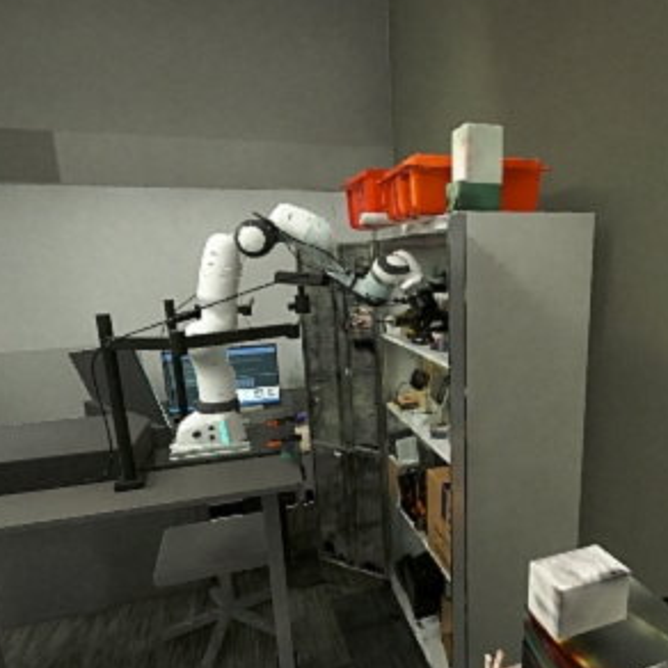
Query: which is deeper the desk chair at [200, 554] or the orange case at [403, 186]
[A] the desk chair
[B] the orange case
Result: [A] the desk chair
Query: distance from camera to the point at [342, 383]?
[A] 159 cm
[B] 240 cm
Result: [B] 240 cm
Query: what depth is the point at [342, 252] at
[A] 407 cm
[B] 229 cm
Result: [B] 229 cm
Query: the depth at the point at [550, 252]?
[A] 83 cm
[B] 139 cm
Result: [B] 139 cm
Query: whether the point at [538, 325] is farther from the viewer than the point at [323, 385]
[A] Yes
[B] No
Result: [B] No
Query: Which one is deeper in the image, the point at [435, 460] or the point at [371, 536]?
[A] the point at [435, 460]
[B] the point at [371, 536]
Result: [B] the point at [371, 536]
